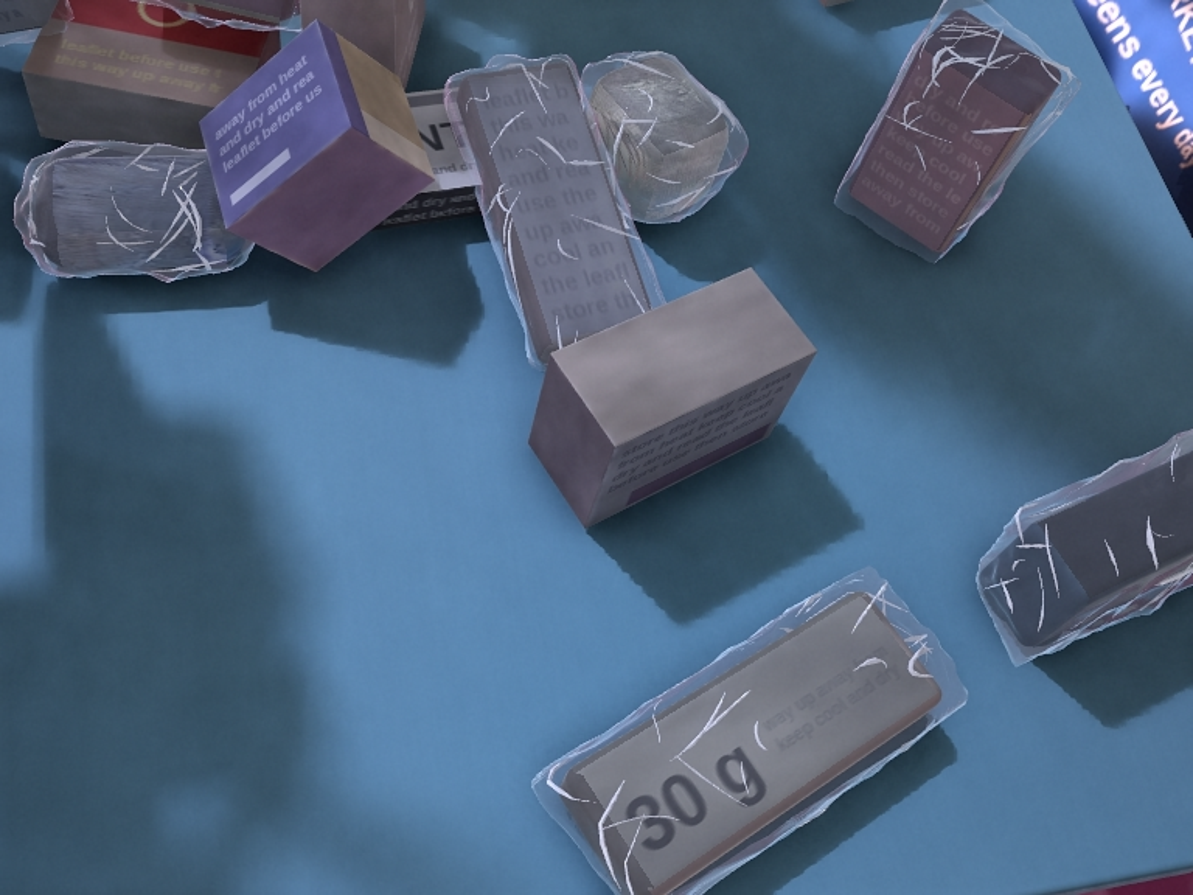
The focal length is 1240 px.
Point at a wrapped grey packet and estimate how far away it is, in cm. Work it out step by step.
Location: (735, 735)
Edges: (584, 856), (930, 630)
Apparent size = sqrt((930 - 584)^2 + (856 - 630)^2) = 413 px
True size: about 9.1 cm
Depth = focal length * true size / apparent size = 1240 * 9.1 / 413 = 27.3 cm
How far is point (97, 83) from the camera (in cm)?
31.0
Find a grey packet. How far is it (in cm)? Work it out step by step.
Location: (528, 184)
Edges: (484, 225), (616, 179)
Apparent size = sqrt((616 - 484)^2 + (225 - 179)^2) = 140 px
True size: about 3.6 cm
Depth = focal length * true size / apparent size = 1240 * 3.6 / 140 = 31.9 cm
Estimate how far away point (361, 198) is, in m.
0.30
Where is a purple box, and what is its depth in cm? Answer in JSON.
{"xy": [277, 132], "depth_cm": 29.4}
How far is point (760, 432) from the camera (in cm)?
31.2
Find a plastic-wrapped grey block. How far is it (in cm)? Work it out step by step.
Location: (100, 205)
Edges: (131, 274), (138, 144)
Apparent size = sqrt((138 - 131)^2 + (274 - 144)^2) = 130 px
True size: about 3.2 cm
Depth = focal length * true size / apparent size = 1240 * 3.2 / 130 = 30.5 cm
